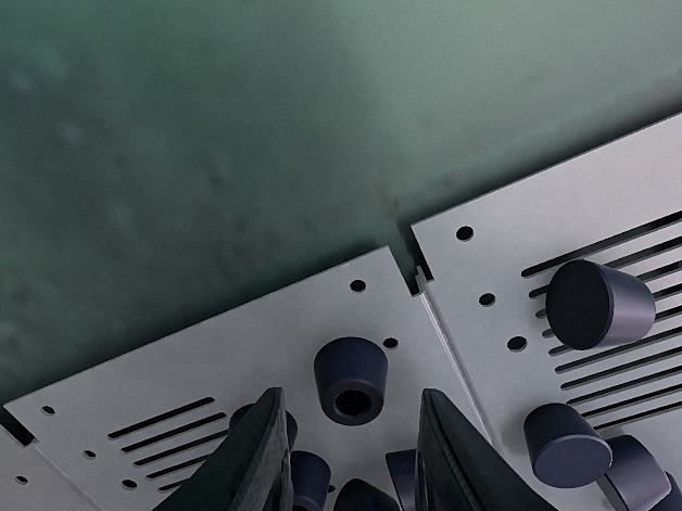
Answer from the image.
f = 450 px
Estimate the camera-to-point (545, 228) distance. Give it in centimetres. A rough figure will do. 10 centimeters
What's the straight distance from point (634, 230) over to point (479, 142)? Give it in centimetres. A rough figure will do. 4 centimeters
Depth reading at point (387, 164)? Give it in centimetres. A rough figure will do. 10 centimeters
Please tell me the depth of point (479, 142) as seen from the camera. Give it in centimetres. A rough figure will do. 10 centimeters
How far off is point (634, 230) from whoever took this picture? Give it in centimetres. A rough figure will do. 11 centimeters
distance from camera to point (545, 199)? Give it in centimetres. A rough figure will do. 9 centimeters
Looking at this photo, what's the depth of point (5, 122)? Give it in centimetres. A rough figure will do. 9 centimeters
